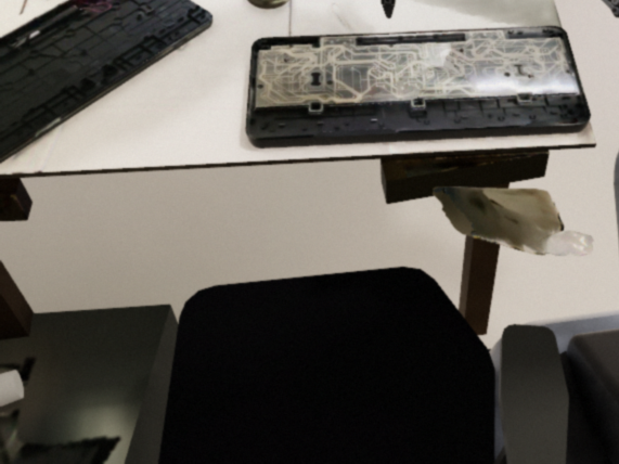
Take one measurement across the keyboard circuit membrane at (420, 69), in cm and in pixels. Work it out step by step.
Actual size ≈ 42.9 cm
Edges: (258, 77), (566, 62)
Size in pixels = √((566 - 258)² + (77 - 62)²) = 308 px
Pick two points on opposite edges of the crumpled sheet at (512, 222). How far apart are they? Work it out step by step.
Actual size ≈ 8.0 cm
Edges: (512, 248), (514, 188)
Size in pixels = √((514 - 512)² + (248 - 188)²) = 60 px
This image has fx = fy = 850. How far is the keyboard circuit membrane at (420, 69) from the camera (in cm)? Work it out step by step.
Depth = focal length · actual size / size in pixels = 850 · 42.9 / 308 = 118.4 cm
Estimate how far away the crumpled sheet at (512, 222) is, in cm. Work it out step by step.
Depth = focal length · actual size / size in pixels = 850 · 8.0 / 60 = 113.3 cm
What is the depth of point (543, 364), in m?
0.908
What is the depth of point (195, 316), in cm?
123.2
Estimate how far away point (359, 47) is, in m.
1.203
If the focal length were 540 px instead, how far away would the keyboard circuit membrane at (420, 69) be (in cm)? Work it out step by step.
Depth = focal length · actual size / size in pixels = 540 · 42.9 / 308 = 75.2 cm
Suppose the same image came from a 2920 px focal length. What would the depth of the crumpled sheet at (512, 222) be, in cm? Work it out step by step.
Depth = focal length · actual size / size in pixels = 2920 · 8.0 / 60 = 389.3 cm
